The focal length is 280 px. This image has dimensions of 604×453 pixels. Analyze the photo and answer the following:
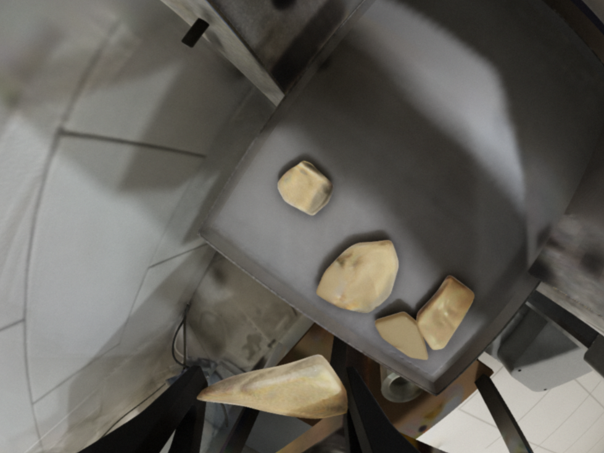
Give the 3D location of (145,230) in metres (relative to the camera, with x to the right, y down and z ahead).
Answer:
(-0.301, 0.007, 0.483)

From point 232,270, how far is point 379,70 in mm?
908

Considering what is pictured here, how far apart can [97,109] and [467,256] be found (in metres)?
0.427

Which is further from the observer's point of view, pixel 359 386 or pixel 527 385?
pixel 527 385

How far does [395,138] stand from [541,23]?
27.9cm

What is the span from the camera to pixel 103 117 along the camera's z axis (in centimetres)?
24.7

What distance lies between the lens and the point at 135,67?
0.795 feet

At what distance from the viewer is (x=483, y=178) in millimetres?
244

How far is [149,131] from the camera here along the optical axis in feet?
1.111

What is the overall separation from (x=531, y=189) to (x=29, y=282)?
623mm

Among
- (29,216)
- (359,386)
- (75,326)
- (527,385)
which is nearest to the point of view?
(359,386)

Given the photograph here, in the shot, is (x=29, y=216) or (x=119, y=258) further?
(x=119, y=258)

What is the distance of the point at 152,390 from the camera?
1.239 m

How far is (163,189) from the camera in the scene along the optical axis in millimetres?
464

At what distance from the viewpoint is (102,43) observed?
182 millimetres

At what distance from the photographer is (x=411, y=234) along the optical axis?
266 millimetres

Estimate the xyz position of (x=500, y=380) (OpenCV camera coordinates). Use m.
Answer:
(0.879, 0.683, 0.898)

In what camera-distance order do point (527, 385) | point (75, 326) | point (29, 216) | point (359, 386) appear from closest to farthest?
point (359, 386)
point (29, 216)
point (75, 326)
point (527, 385)

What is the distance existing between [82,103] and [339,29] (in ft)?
0.886

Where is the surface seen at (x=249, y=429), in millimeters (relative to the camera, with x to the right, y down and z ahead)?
(-141, 535, 601)

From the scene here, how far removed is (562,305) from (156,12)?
556 mm

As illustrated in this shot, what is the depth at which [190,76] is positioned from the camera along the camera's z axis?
33.9 centimetres

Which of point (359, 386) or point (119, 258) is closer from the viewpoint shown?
point (359, 386)
